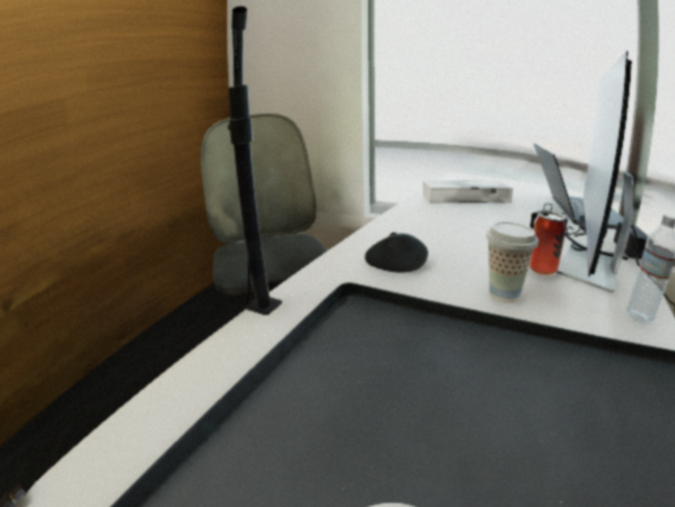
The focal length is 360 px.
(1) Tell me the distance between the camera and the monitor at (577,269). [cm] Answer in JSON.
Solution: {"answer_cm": 70.3}
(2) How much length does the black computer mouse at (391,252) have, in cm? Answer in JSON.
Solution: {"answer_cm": 12.1}
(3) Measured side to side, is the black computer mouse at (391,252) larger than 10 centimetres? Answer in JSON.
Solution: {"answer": false}
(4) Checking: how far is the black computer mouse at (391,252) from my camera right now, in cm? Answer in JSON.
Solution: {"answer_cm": 69.3}
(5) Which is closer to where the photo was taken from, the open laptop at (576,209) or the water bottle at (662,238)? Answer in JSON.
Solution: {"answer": "water bottle"}
